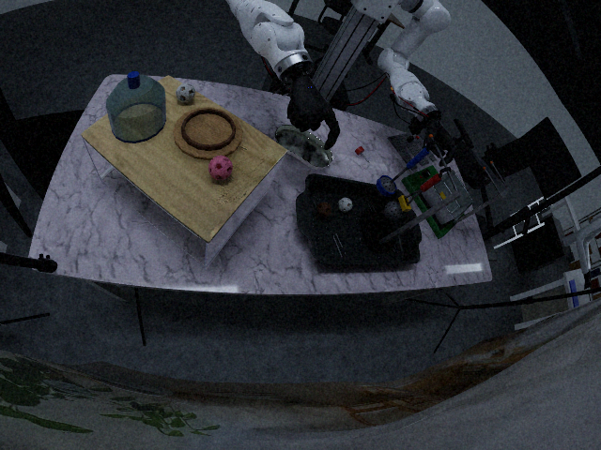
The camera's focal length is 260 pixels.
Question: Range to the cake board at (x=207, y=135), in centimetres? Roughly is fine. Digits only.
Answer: 45

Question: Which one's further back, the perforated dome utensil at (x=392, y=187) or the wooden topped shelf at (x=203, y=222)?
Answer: perforated dome utensil

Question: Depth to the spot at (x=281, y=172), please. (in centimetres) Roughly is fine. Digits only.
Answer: 72

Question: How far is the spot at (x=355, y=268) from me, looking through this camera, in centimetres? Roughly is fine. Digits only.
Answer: 68

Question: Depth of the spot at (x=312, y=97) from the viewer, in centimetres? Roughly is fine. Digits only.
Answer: 47

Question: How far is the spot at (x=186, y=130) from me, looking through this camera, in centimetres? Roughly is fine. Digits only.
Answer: 44

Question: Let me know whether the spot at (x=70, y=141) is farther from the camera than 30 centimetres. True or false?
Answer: true

